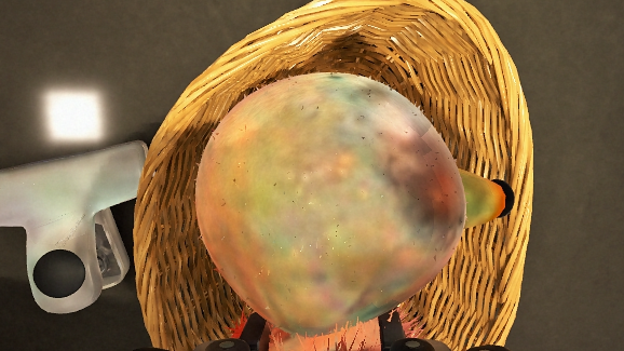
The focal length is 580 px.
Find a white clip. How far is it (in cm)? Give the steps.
Position in the image: (76, 224)
Opposite edges: (67, 154), (97, 297)
Span in the image = √((97 - 67)² + (297 - 154)²) = 146 px
Real span ≈ 6.8 cm
Distance from the camera = focal length · real span / span in the image = 580 · 6.8 / 146 = 27.0 cm
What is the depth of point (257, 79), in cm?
24.1
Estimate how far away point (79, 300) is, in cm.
26.2
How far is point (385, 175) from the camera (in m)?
0.155
